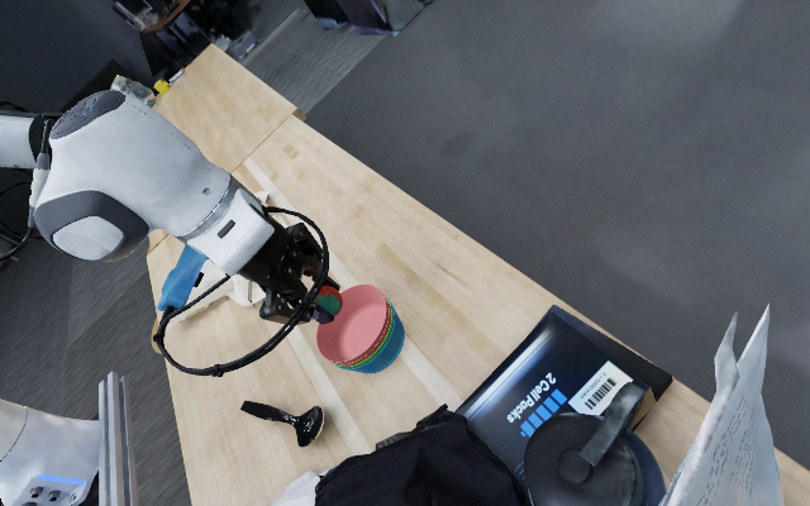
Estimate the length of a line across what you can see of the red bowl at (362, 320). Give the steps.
Real span ≈ 11.9 cm
Opposite edges: (329, 360), (379, 290)
Span in pixels = sqrt((379 - 329)^2 + (360 - 290)^2) = 86 px
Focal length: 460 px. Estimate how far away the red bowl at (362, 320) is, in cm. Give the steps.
Depth = focal length * real span / span in pixels = 460 * 11.9 / 86 = 63.7 cm
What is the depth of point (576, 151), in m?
2.023
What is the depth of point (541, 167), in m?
2.078
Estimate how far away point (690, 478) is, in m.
0.182
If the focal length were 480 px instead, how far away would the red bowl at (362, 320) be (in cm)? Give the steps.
Depth = focal length * real span / span in pixels = 480 * 11.9 / 86 = 66.4 cm
